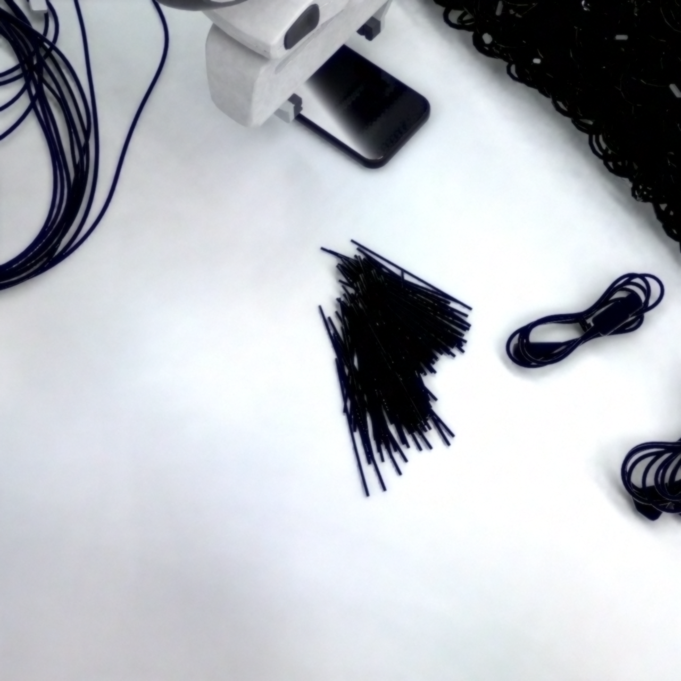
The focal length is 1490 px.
**Question:** What distance separates the black cable @ column 1, row 280 from the camera? Tell me briefly.
**Answer:** 104.1 cm or so.

**Question:** From where this photo was taken, how far away is the spot at pixel column 48, row 72? Tell me briefly.
**Answer:** About 111.8 cm from the camera.

**Question:** I'd like the distance from the camera to the spot at pixel column 252, row 135. Tell me briefly.
**Answer:** 109.8 cm from the camera.

**Question:** What's the depth of the spot at pixel column 72, row 288 in this frame? Tell me briefly.
**Answer:** Its depth is about 104.6 cm.

**Question:** So how far away from us is the spot at pixel column 313, row 124 in this picture? Tell me briefly.
**Answer:** Looks like 108.8 cm.

**Question:** Let me check the distance from the black cable @ column 1, row 280 to the spot at pixel column 91, row 466. Tell me briefly.
**Answer:** roughly 15.4 cm

**Question:** For the log: distance between the spot at pixel column 72, row 288 and the spot at pixel column 313, row 124? Tell me briefly.
**Answer:** 21.1 cm

**Question:** Are the camera and the spot at pixel column 91, row 466 separated by more than 200 cm?
**Answer:** No

